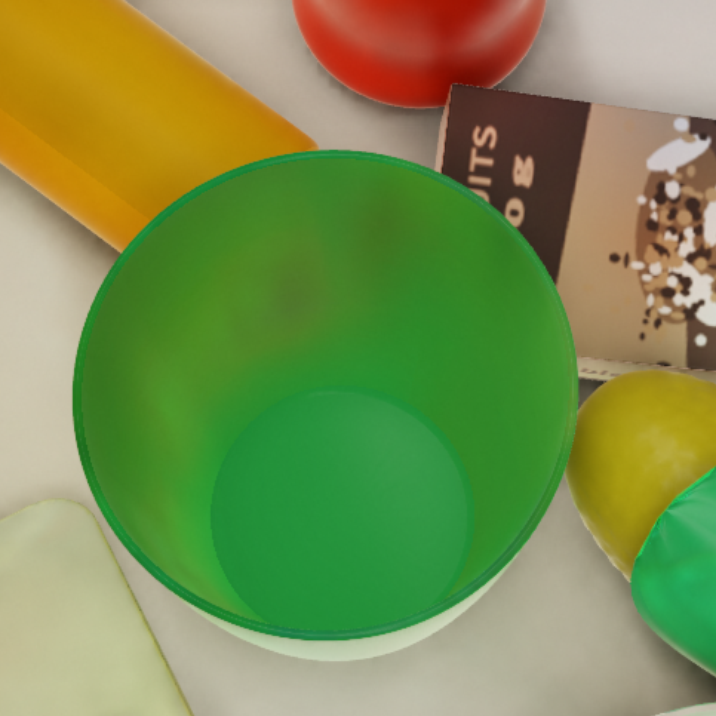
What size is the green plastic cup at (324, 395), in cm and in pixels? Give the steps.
Actual span ≈ 8.2 cm
Edges: (175, 595), (476, 194)
Span in the image = √((476 - 175)² + (595 - 194)²) = 501 px
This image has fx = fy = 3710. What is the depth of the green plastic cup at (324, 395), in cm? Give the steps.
Distance = focal length · actual span / span in the image = 3710 · 8.2 / 501 = 60.7 cm
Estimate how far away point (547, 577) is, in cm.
63.9
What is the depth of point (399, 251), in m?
0.596
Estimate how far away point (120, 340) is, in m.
0.579
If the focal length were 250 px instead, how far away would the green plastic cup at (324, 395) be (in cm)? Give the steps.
Distance = focal length · actual span / span in the image = 250 · 8.2 / 501 = 4.1 cm
